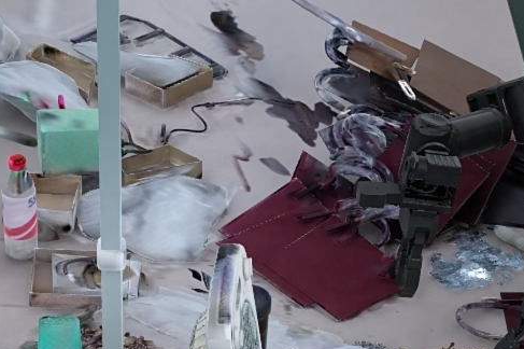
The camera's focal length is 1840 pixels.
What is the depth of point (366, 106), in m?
3.859
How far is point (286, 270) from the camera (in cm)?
353.8
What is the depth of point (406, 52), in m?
4.027
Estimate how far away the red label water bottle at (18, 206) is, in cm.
346.4
